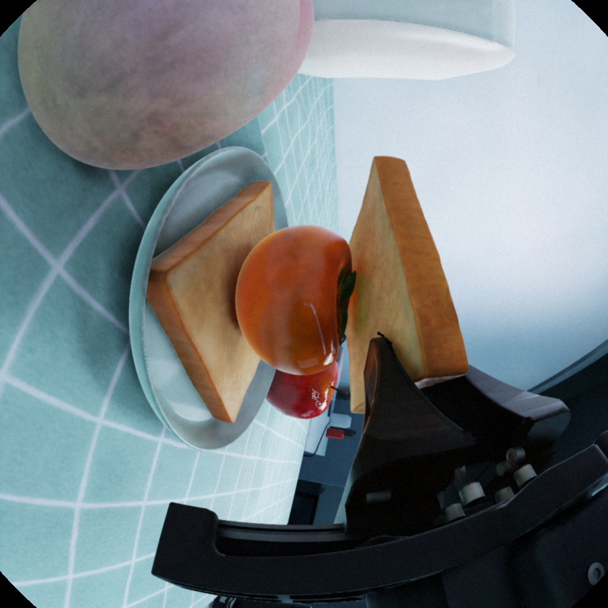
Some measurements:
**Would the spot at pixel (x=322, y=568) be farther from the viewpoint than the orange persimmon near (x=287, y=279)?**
No.

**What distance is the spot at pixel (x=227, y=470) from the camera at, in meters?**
0.206 meters.

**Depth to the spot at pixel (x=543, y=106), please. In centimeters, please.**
32.4 centimeters.

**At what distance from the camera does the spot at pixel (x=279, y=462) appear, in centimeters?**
38.0 centimeters.

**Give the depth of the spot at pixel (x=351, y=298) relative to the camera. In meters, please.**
0.184 meters.

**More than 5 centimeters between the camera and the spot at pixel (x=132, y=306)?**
Yes.

